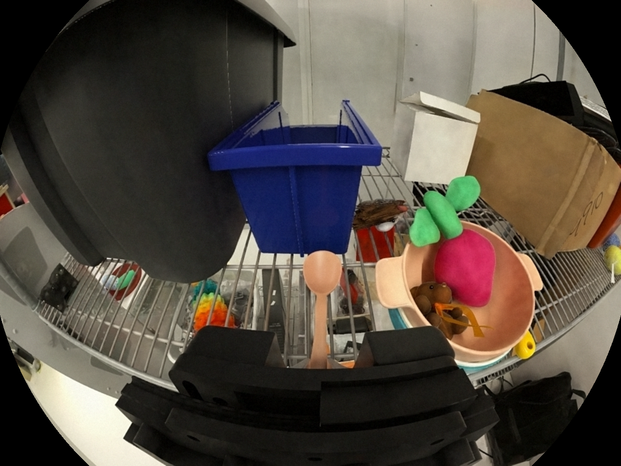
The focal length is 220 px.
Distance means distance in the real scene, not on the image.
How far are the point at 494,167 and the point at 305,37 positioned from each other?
0.926 meters

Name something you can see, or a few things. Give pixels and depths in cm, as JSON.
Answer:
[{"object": "magenta plush beet", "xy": [470, 286], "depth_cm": 13.6}, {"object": "black equipment", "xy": [516, 92], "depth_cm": 23.1}, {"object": "blue plastic bin", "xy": [275, 161], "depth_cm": 15.7}, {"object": "white cardboard box", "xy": [427, 137], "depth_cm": 32.7}, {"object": "pink spoon", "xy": [327, 271], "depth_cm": 20.4}, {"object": "small dark circuit board", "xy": [63, 277], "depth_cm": 17.9}]

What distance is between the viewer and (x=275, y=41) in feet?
1.036

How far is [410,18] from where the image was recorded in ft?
2.015

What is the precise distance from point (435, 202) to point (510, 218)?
29.3cm

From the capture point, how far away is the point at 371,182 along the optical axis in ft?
4.077

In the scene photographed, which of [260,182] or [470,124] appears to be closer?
[260,182]

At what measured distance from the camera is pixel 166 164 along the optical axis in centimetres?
13.0

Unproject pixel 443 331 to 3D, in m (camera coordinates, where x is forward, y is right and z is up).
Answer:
(0.128, 0.095, -0.071)

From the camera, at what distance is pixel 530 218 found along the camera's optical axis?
0.801 ft

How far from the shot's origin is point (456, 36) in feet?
2.070

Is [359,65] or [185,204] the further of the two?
[359,65]

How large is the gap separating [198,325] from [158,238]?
497 millimetres

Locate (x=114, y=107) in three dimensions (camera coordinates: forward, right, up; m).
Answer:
(0.081, -0.120, 0.077)

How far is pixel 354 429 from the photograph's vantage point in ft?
0.085

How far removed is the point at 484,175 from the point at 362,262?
33.8 centimetres

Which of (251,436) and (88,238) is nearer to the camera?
(251,436)

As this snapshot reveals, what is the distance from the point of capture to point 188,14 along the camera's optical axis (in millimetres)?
79
